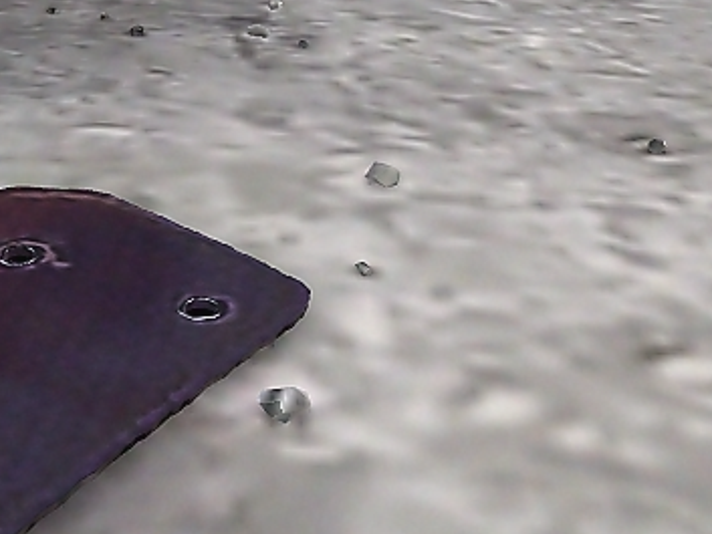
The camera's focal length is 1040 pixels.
Q: I want to know how far the spot at pixel (462, 127) is from the camera. Round it. Tell me briefly.
A: Around 54 cm.
Q: How far is the spot at pixel (462, 127) from the spot at pixel (41, 198)? Round it. Answer in a sentence.
A: My estimate is 23 cm.
Q: So how far away from us is the spot at pixel (295, 337) in this picture? Round it. Tell me briefly.
A: Roughly 36 cm from the viewpoint.
Q: how far apart the spot at pixel (69, 404) and the spot at pixel (7, 131)
Round it. Answer in a sentence.
A: My estimate is 22 cm.
Q: Estimate the camera's range to the spot at pixel (460, 476). Round it. Tell me briefly.
A: 31 cm.
Q: how far between the spot at pixel (295, 337) and the spot at pixel (111, 275)
Round it. Answer in a sentence.
A: That's roughly 7 cm.
